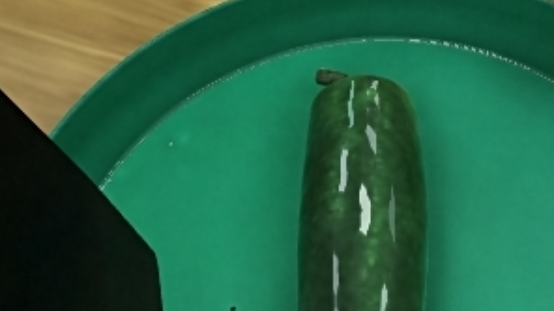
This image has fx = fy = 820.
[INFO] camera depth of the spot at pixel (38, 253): 0.047 meters
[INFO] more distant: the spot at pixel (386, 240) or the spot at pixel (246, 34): The spot at pixel (246, 34)
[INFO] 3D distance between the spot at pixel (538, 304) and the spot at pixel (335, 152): 0.062 meters
